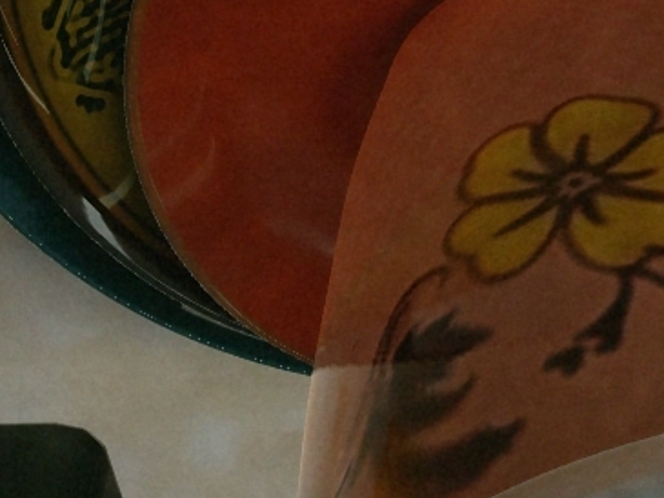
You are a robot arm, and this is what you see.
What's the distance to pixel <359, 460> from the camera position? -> 10.9 centimeters
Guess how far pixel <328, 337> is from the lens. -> 13.2 centimeters
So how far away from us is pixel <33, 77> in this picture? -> 19.2 centimeters
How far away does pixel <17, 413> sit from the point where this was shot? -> 27.3 centimeters
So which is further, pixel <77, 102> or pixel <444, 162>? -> pixel <77, 102>
